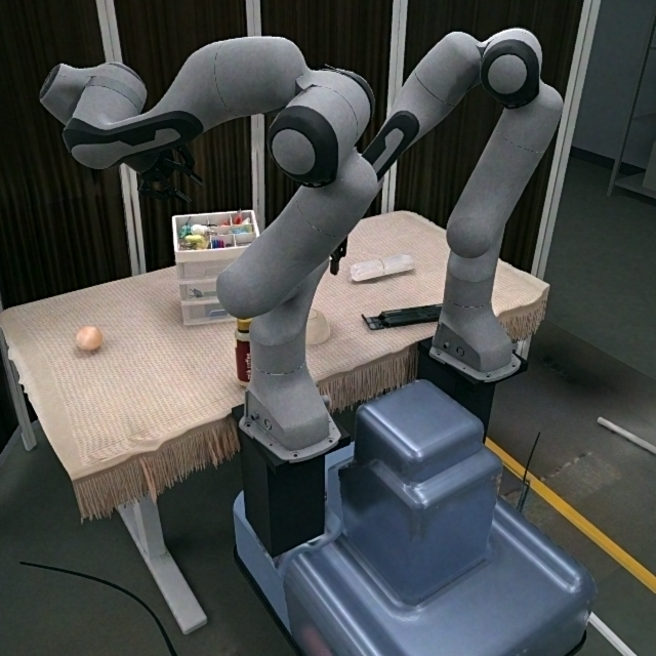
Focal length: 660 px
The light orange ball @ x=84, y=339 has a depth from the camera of 1.59 meters.
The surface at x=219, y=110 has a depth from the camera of 0.99 meters.
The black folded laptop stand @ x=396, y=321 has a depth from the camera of 1.72 meters.
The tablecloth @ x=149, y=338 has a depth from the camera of 1.67 meters.
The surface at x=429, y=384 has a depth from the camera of 1.47 meters.
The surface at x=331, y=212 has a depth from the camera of 1.02 meters.
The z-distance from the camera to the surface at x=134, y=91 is 1.11 meters.
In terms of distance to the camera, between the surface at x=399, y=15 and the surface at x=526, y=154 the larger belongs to the surface at x=399, y=15.
